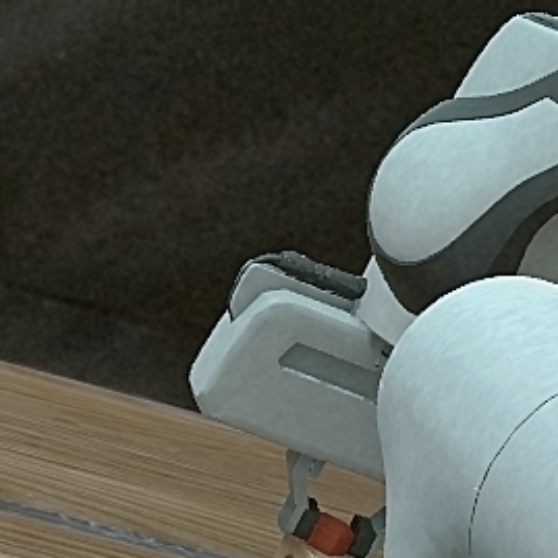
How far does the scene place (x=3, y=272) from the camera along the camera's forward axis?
7.178 ft

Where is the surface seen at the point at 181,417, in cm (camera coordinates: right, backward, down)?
(-6.5, -219.2, 9.2)

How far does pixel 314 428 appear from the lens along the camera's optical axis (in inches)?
64.33

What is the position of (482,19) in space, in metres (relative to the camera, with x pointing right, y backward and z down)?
(0.134, -2.173, -0.171)

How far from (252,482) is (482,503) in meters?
1.010

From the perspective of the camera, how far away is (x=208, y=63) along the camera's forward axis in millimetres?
2161

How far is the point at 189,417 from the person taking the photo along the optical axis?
2.197 meters

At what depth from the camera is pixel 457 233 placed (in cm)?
145.5

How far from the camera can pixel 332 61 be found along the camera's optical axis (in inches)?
85.43

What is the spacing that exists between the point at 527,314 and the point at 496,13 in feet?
3.385

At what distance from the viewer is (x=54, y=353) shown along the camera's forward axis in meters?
2.209

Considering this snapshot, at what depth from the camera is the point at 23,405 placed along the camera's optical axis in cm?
211.9

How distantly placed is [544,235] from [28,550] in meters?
0.534

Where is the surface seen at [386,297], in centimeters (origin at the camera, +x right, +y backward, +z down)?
(5.3, -160.9, 0.9)

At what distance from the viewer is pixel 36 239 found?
2.183 meters
